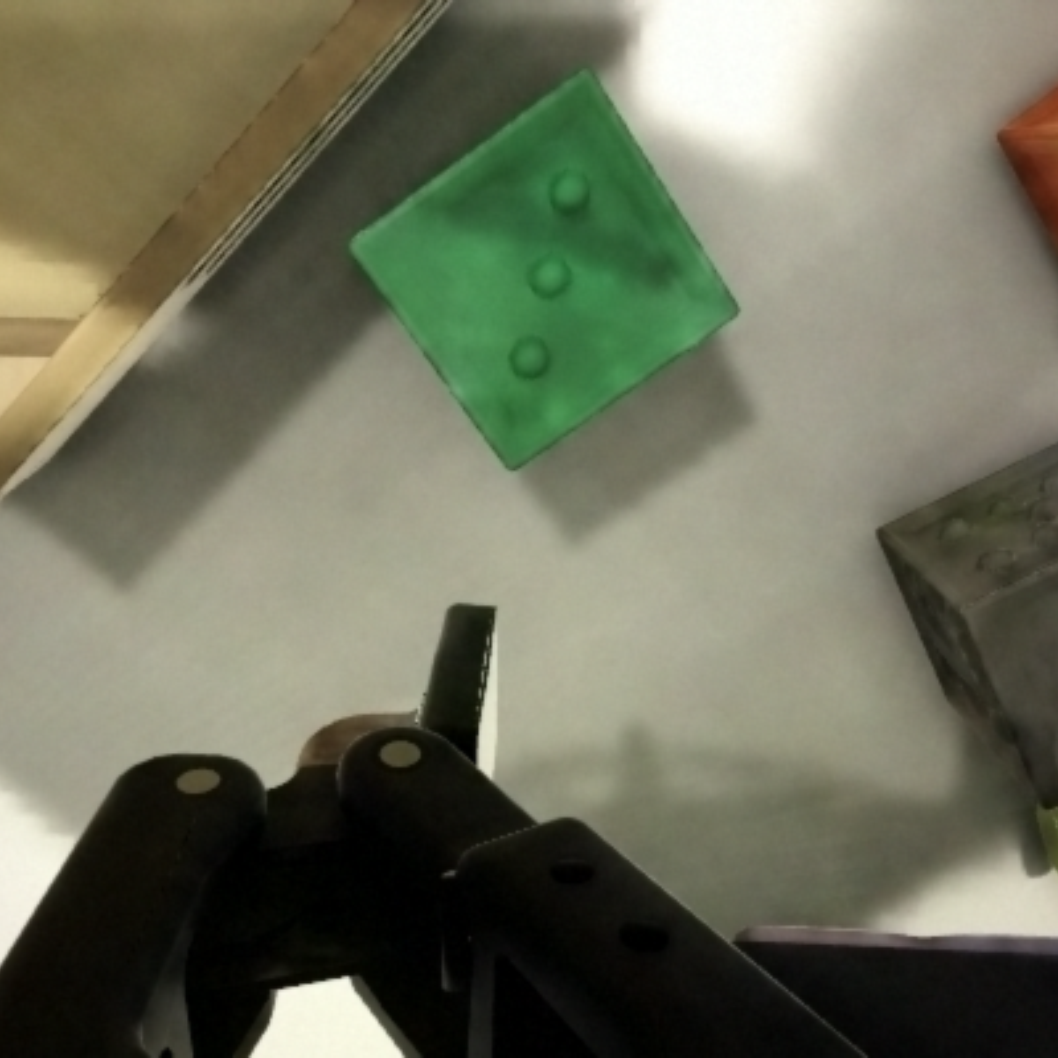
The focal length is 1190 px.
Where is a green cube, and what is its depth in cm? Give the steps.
Location: (527, 271)
Edge pixels: (427, 359), (665, 187)
Span in pixels = √((665 − 427)² + (359 − 187)²) = 294 px
True span ≈ 5.4 cm
Distance = focal length × true span / span in pixels = 1190 × 5.4 / 294 = 21.9 cm
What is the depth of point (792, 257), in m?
0.276
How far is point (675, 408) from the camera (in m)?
0.285
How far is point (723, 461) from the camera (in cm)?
29.0
